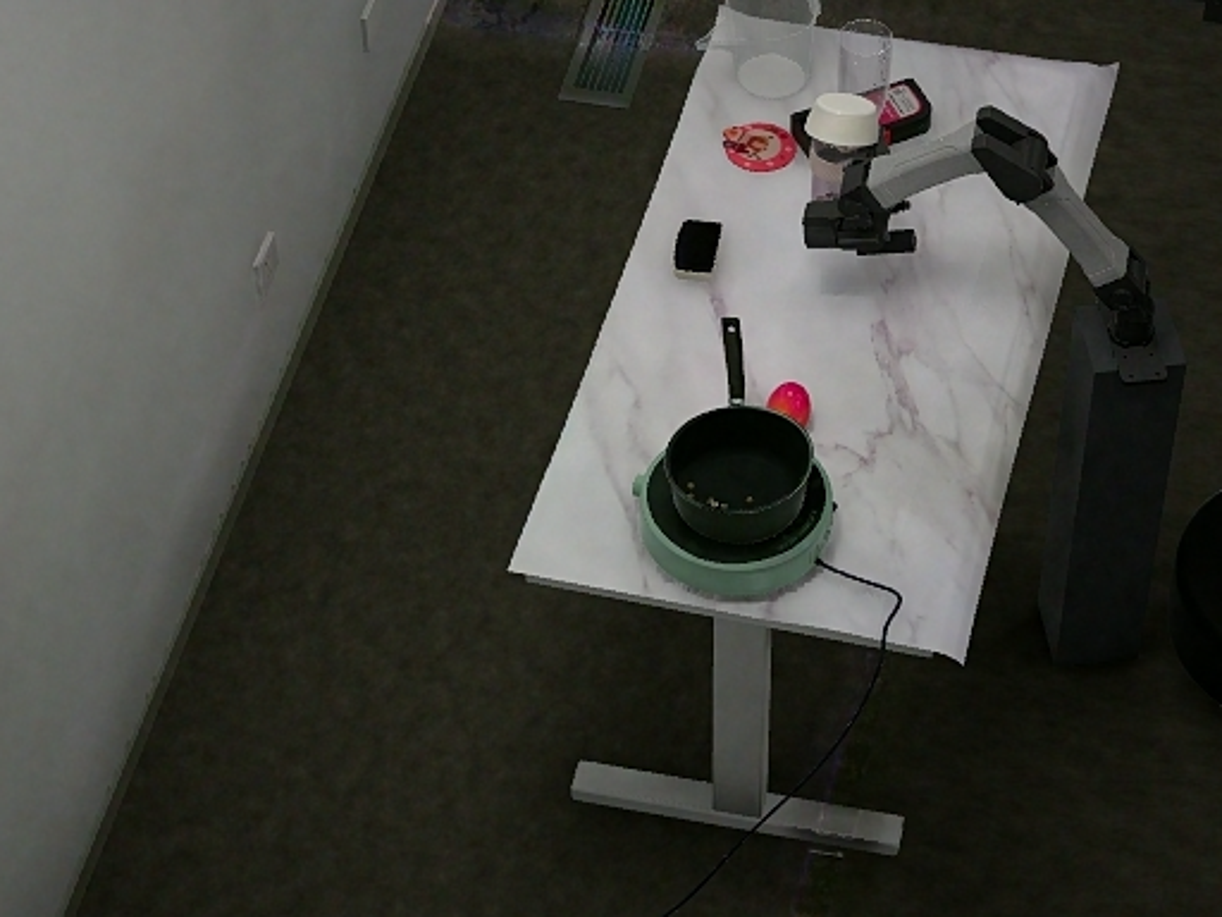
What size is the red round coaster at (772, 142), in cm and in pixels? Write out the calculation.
True span: about 11.6 cm
Edge pixels: (723, 146), (796, 146)
Apparent span = 796 - 723 = 73 px
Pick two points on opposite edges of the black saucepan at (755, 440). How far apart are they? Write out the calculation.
True span: about 18.1 cm
Edge pixels: (695, 415), (811, 465)
Apparent span = sqrt((811 - 695)^2 + (465 - 415)^2) = 126 px
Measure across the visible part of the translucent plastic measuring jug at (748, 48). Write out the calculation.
True span: about 19.1 cm
Edge pixels: (696, 48), (810, 48)
Apparent span = 810 - 696 = 114 px
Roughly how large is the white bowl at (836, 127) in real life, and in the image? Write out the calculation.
True span: about 10.7 cm
Edge pixels: (806, 119), (877, 119)
Apparent span = 877 - 806 = 71 px
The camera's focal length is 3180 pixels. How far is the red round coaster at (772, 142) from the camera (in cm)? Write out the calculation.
Distance = focal length * true span / apparent span = 3180 * 11.6 / 73 = 505.3 cm
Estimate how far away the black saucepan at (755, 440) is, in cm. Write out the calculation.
Distance = focal length * true span / apparent span = 3180 * 18.1 / 126 = 456.8 cm
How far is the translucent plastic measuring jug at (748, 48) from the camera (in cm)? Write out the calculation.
Distance = focal length * true span / apparent span = 3180 * 19.1 / 114 = 532.8 cm
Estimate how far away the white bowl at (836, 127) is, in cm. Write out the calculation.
Distance = focal length * true span / apparent span = 3180 * 10.7 / 71 = 479.2 cm
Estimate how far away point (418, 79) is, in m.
6.29
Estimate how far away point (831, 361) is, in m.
4.77
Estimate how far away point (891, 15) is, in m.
6.39
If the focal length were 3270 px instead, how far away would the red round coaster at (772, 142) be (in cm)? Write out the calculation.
Distance = focal length * true span / apparent span = 3270 * 11.6 / 73 = 519.6 cm
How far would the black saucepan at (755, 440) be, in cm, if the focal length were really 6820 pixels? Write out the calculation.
Distance = focal length * true span / apparent span = 6820 * 18.1 / 126 = 979.7 cm
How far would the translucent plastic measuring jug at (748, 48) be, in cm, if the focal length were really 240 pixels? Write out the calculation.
Distance = focal length * true span / apparent span = 240 * 19.1 / 114 = 40.2 cm
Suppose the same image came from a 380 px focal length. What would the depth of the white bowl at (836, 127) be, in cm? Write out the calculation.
Distance = focal length * true span / apparent span = 380 * 10.7 / 71 = 57.3 cm
